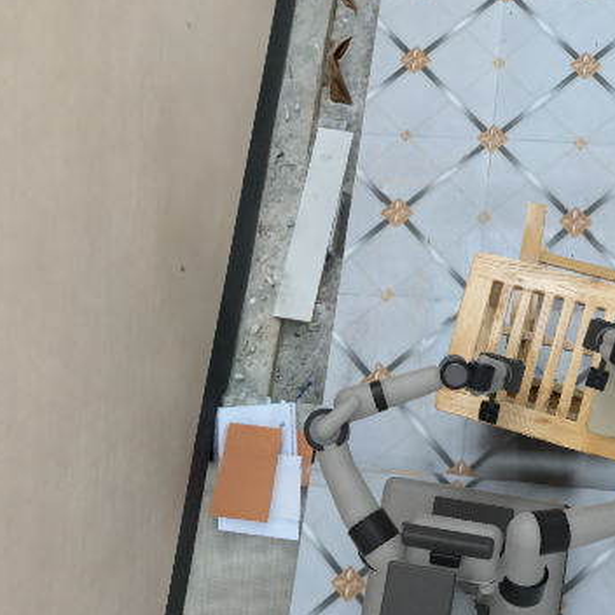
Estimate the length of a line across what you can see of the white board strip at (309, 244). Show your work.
Physical span: about 61.4 cm
Edges: (291, 319), (337, 131)
Apparent span = sqrt((337 - 291)^2 + (319 - 131)^2) = 194 px
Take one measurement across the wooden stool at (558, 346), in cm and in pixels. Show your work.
Physical span: about 37.8 cm
Edges: (535, 438), (578, 274)
Apparent span = sqrt((578 - 535)^2 + (438 - 274)^2) = 170 px
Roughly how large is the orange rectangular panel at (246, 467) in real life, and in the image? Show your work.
Physical span: about 25.7 cm
Edges: (238, 518), (253, 424)
Apparent span = sqrt((253 - 238)^2 + (518 - 424)^2) = 95 px
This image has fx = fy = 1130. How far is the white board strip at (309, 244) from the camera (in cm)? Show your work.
Depth = focal length * physical span / apparent span = 1130 * 61.4 / 194 = 357.6 cm
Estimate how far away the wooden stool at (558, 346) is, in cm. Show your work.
Depth = focal length * physical span / apparent span = 1130 * 37.8 / 170 = 251.3 cm
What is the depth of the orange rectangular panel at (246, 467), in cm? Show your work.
Depth = focal length * physical span / apparent span = 1130 * 25.7 / 95 = 305.7 cm
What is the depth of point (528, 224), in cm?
289.3
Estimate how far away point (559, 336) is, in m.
2.53
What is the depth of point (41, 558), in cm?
213.8
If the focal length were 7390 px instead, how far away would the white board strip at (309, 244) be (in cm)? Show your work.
Depth = focal length * physical span / apparent span = 7390 * 61.4 / 194 = 2338.9 cm
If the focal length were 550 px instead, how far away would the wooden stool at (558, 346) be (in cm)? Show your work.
Depth = focal length * physical span / apparent span = 550 * 37.8 / 170 = 122.3 cm
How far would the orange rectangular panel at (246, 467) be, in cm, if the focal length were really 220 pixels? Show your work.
Depth = focal length * physical span / apparent span = 220 * 25.7 / 95 = 59.5 cm
